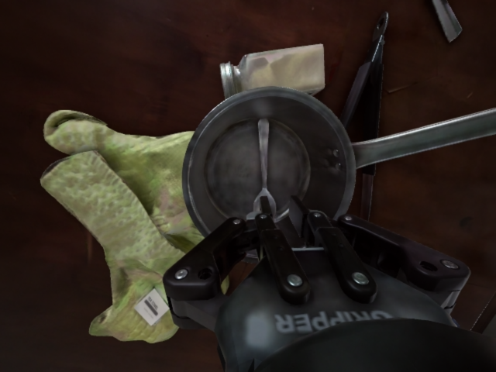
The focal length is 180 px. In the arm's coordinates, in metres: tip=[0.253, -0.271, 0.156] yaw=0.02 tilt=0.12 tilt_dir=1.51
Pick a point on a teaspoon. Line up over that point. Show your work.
Teaspoon: at (263, 149)
Where the gripper would land: (268, 187)
Error right in the image ~ -0.007 m
Error up in the image ~ 0.050 m
Image right, in the arm's axes = (cos(yaw), sin(yaw)) = (cos(0.02), sin(0.02)) = (1.000, 0.020)
Image up, in the arm's axes = (-sin(yaw), cos(yaw)) = (-0.020, 1.000)
Move = error right * image right + error up * image up = -0.007 * (1.000, 0.020) + 0.050 * (-0.020, 1.000) = (-0.008, 0.050) m
Target = tip + move = (0.253, -0.271) + (-0.008, 0.050) = (0.245, -0.221) m
Distance to move = sqrt((-0.008)**2 + 0.050**2) = 0.051 m
Lined up before the move (within 0.02 m)? 0.051 >= 0.02, so no
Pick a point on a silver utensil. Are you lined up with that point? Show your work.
Silver utensil: at (448, 18)
Where the gripper would land: (268, 187)
Error right in the image ~ 0.207 m
Error up in the image ~ 0.188 m
Image right, in the arm's axes = (cos(yaw), sin(yaw)) = (cos(0.02), sin(0.02)) = (1.000, 0.020)
Image up, in the arm's axes = (-sin(yaw), cos(yaw)) = (-0.020, 1.000)
Move = error right * image right + error up * image up = 0.207 * (1.000, 0.020) + 0.188 * (-0.020, 1.000) = (0.203, 0.192) m
Target = tip + move = (0.253, -0.271) + (0.203, 0.192) = (0.456, -0.079) m
Distance to move = sqrt(0.203**2 + 0.192**2) = 0.279 m
Lined up (within 0.02 m)? 0.279 >= 0.02, so no
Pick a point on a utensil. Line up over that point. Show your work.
Utensil: at (373, 60)
Where the gripper would land: (268, 187)
Error right in the image ~ 0.124 m
Error up in the image ~ 0.147 m
Image right, in the arm's axes = (cos(yaw), sin(yaw)) = (cos(0.02), sin(0.02)) = (1.000, 0.020)
Image up, in the arm's axes = (-sin(yaw), cos(yaw)) = (-0.020, 1.000)
Move = error right * image right + error up * image up = 0.124 * (1.000, 0.020) + 0.147 * (-0.020, 1.000) = (0.121, 0.149) m
Target = tip + move = (0.253, -0.271) + (0.121, 0.149) = (0.374, -0.122) m
Distance to move = sqrt(0.121**2 + 0.149**2) = 0.192 m
Lined up before the move (within 0.02 m)? 0.192 >= 0.02, so no
